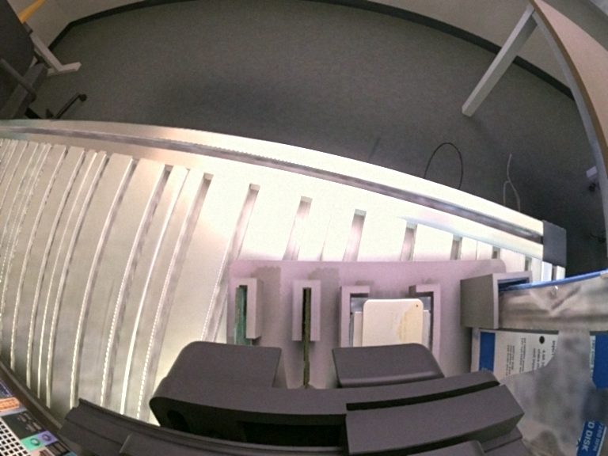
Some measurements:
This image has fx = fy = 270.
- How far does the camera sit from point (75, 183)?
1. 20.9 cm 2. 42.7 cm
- 1
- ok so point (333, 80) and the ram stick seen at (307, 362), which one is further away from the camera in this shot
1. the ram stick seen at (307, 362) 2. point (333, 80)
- 2
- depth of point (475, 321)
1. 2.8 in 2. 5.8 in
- 2
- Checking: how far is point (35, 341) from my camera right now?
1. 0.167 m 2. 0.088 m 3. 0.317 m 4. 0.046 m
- 1
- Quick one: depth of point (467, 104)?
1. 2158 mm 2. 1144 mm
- 2
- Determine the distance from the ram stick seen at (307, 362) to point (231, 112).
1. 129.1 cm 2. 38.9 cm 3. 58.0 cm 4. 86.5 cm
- 1
